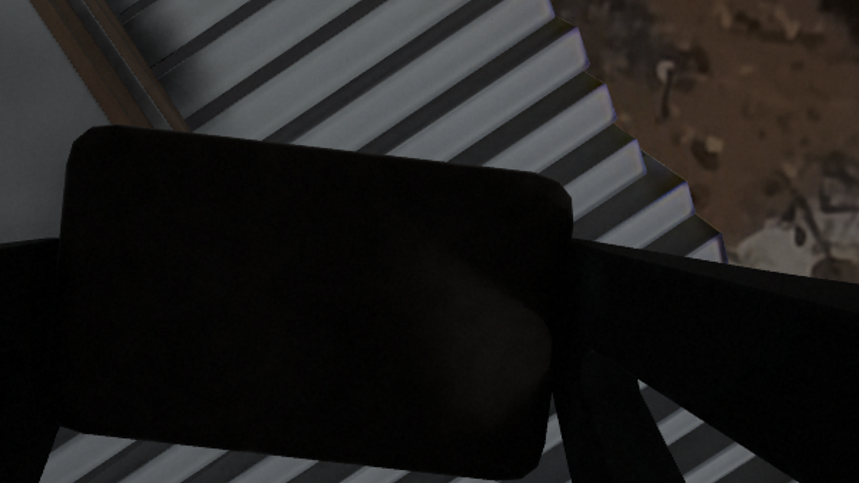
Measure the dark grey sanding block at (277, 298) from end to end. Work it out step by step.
Physical span: about 5.3 cm
Edge pixels: (56, 273), (560, 331)
Span in pixels = sqrt((560 - 56)^2 + (331 - 273)^2) = 507 px
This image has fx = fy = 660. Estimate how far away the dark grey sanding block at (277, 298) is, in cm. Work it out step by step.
Distance = focal length * physical span / span in pixels = 660 * 5.3 / 507 = 6.9 cm
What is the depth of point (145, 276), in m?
0.069
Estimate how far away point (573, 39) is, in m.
0.177
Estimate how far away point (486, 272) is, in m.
0.069
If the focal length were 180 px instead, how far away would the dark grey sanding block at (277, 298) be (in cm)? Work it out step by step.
Distance = focal length * physical span / span in pixels = 180 * 5.3 / 507 = 1.9 cm
